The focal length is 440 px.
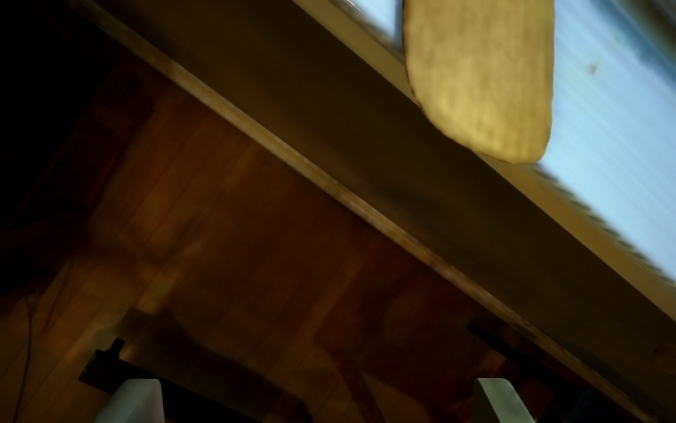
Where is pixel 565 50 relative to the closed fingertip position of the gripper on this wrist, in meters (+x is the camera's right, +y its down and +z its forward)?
(0.101, -0.113, 0.077)

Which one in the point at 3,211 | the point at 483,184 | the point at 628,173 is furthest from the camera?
the point at 3,211

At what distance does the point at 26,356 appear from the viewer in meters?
1.056

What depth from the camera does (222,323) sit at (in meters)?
1.152

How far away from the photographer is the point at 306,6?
0.232 metres

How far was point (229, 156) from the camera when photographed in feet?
3.655

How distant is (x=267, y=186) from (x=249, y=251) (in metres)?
0.175

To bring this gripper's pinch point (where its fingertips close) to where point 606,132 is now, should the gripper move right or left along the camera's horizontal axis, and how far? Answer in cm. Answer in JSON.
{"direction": "right", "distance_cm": 12.4}

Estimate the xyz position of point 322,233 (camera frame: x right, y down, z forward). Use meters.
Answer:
(-0.041, 0.058, 1.188)

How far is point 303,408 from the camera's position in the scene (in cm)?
122.6

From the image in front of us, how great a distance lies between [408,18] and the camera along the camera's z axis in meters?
0.166

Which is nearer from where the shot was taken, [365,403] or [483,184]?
[483,184]

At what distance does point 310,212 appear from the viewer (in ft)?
3.854

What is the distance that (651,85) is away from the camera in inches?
7.87

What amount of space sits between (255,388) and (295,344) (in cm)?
15.6

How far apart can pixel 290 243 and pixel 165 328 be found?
0.380 m

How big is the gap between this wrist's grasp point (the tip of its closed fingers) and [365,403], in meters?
1.262

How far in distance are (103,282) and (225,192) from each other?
36.4cm

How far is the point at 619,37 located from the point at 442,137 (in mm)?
161

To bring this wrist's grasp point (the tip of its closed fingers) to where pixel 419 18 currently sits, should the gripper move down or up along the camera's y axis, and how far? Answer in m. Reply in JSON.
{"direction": "up", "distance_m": 0.117}

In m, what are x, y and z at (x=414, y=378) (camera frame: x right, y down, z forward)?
(0.222, 0.486, 1.293)

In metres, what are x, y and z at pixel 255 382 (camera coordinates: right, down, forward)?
(-0.220, 0.456, 1.188)

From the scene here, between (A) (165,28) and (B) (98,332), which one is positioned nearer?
(A) (165,28)

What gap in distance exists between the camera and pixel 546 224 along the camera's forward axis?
1.242 feet

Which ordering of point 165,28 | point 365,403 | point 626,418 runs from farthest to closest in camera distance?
point 626,418
point 365,403
point 165,28

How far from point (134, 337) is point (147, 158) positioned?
44.8cm
